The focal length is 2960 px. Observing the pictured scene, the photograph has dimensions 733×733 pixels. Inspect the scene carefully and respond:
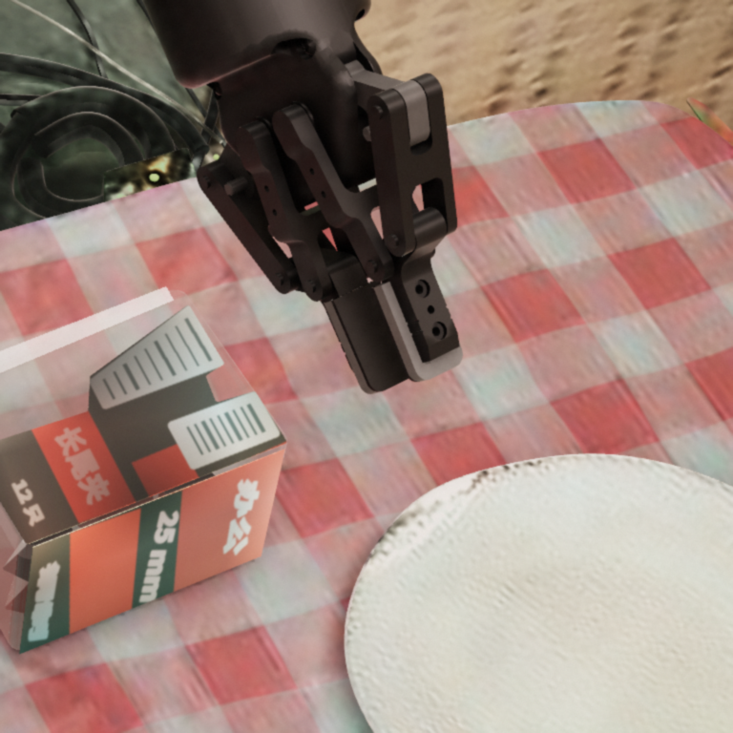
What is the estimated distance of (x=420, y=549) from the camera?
1087mm

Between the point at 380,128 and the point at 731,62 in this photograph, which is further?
the point at 731,62

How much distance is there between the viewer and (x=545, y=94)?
6.107 feet

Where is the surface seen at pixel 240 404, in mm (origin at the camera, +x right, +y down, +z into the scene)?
(-44, 13, 1046)

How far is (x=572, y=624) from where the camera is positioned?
3.578ft

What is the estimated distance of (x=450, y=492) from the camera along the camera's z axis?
3.618 ft

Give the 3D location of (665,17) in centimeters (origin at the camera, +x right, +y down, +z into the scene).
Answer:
(17.7, -20.6, 175.2)

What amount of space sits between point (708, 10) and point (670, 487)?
2.145ft

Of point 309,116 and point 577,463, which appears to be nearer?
point 309,116

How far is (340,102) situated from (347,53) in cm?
1.8

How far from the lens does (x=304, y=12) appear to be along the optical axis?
1.016 metres

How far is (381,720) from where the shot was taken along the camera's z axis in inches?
40.59

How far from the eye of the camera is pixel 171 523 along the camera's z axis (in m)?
1.032

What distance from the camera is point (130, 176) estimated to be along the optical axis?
2194mm

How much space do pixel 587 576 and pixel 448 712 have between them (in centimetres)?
8.7

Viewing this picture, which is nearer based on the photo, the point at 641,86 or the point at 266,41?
the point at 266,41

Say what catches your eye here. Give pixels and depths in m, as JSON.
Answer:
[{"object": "box", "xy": [156, 556], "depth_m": 1.043}]

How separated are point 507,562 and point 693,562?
72mm
